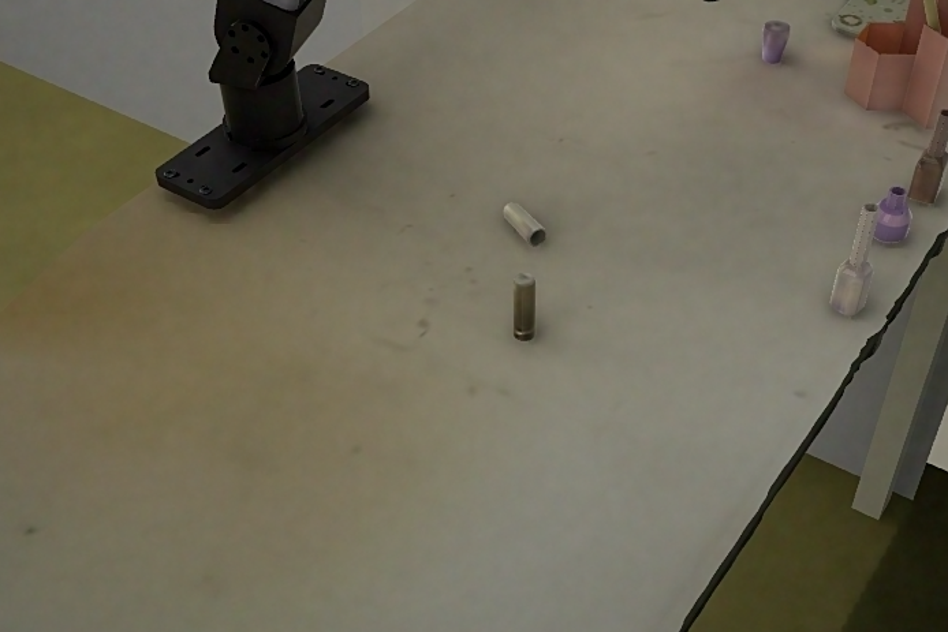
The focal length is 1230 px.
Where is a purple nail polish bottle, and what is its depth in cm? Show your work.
Position in the image: (894, 208)
Opposite edges: (890, 242), (898, 185)
Apparent size = sqrt((898 - 890)**2 + (242 - 185)**2) = 58 px
True size ~ 4.4 cm
Depth = focal length * true size / apparent size = 1230 * 4.4 / 58 = 93.3 cm
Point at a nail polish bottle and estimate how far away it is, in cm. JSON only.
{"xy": [855, 270], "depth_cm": 87.3}
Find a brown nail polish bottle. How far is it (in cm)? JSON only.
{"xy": [930, 186], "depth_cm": 97.8}
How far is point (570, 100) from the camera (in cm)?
109.7
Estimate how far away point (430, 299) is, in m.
0.913
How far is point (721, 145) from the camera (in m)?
1.049
